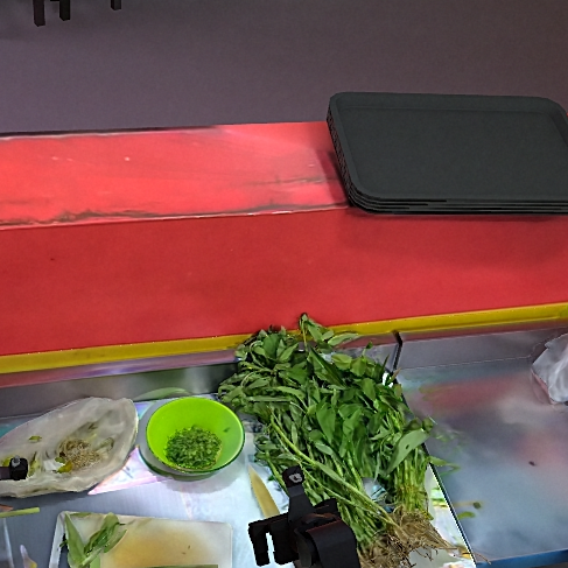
(1) Report the depth value at the dark serving tray at (422, 135).
Solution: 2.07 meters.
(2) What's the depth to the cutting board at (174, 541)?
Solution: 1.84 meters.
(3) Estimate the camera's range to the lime green bowl at (159, 440).
Solution: 1.99 meters.
